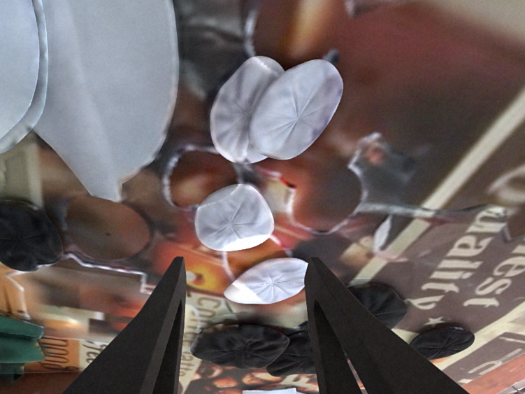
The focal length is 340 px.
**is the white creased disc at 279,131 thinner than 10 millimeters across
(Y/N)**
N

**What's the real length of the white creased disc at 279,131, longest dimension? [mm]**
34 millimeters

